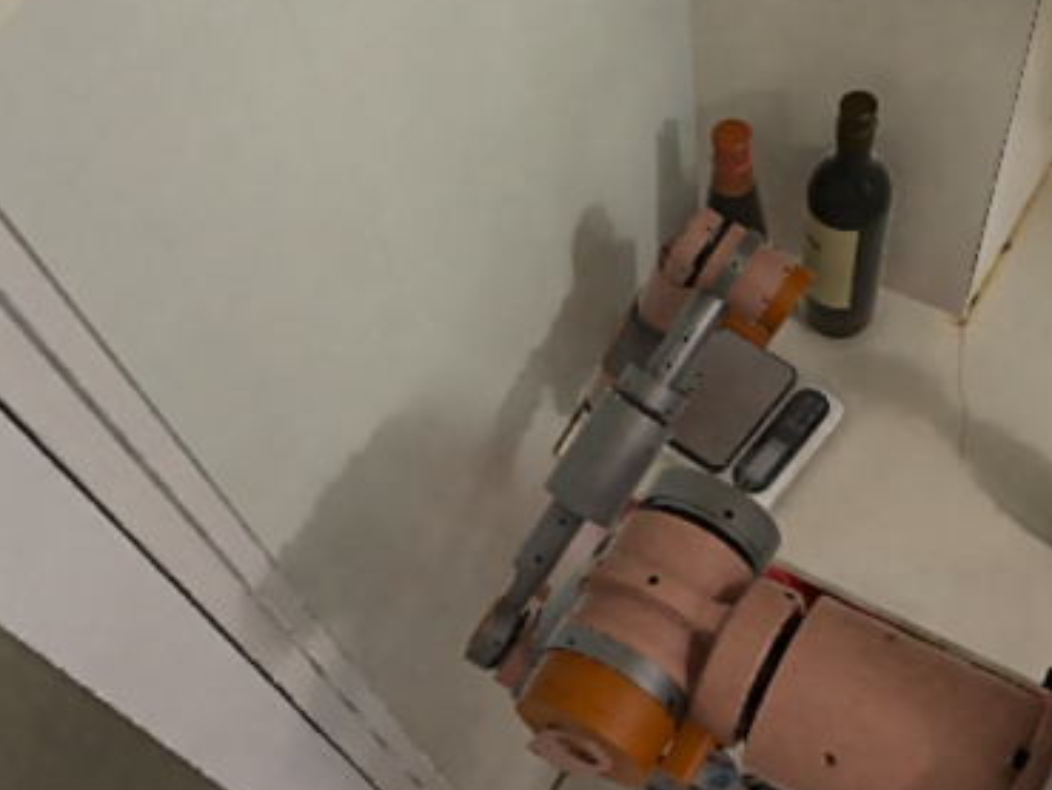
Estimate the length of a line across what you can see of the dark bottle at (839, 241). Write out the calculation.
Actual span ≈ 6.9 cm
Endpoints: (804, 238), (886, 245)
Span in the image = sqrt((886 - 804)^2 + (245 - 238)^2) = 82 px
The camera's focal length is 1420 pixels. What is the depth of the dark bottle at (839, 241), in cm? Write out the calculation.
Depth = focal length * actual span / span in the image = 1420 * 6.9 / 82 = 119.5 cm
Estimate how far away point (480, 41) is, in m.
0.885
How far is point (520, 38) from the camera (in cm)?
93.1
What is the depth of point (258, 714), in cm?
102.8
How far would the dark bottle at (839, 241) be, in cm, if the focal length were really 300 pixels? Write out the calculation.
Depth = focal length * actual span / span in the image = 300 * 6.9 / 82 = 25.2 cm
